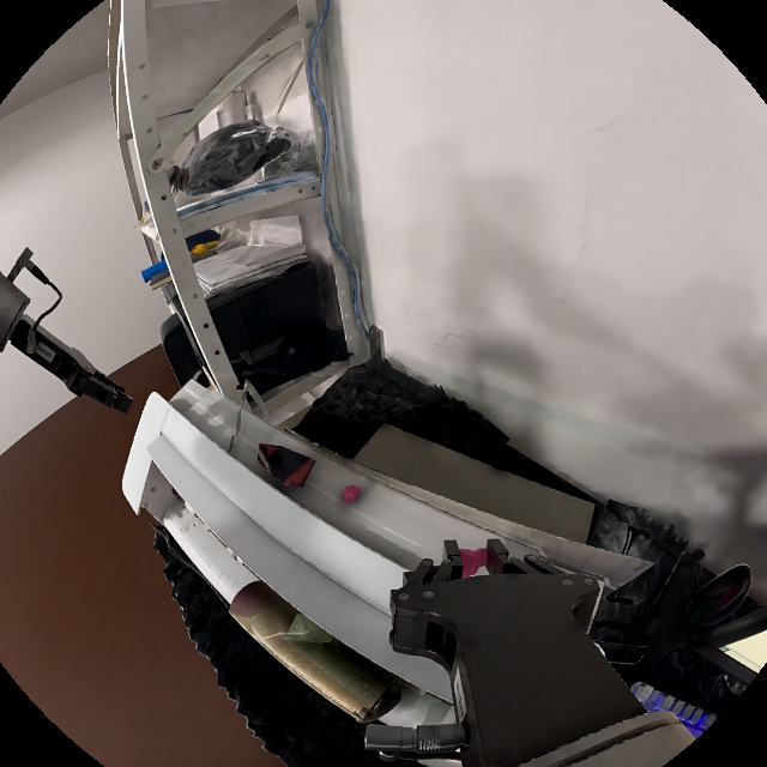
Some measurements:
[INFO] TCP lateral offset to the dark red scrap at x=289, y=464 (millimeters; use signs: + is left): 141
[INFO] the flat rectangular board at x=400, y=467 left-right offset from the fingertips (millimeters; count left as positive): 46
[INFO] gripper approach offset of the flat rectangular board at x=400, y=467 (millimeters): 287
